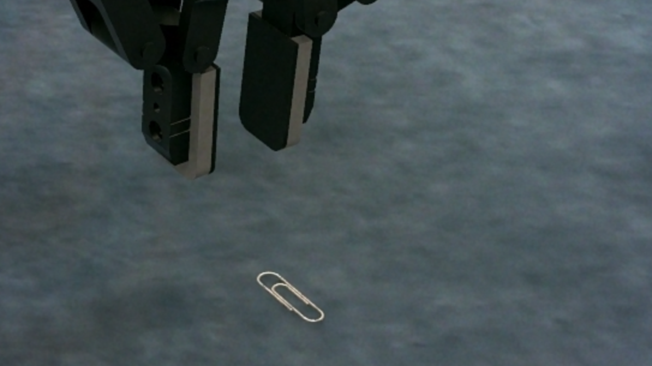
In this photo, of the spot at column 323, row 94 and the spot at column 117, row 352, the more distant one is the spot at column 323, row 94.
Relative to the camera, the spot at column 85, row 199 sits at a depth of 26.6 inches.
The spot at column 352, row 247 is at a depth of 26.1 inches.
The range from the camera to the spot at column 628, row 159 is 28.2 inches.
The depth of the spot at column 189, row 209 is 26.6 inches.
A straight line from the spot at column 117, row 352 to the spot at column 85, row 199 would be 3.1 inches long.
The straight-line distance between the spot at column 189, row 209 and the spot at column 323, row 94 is 3.4 inches.
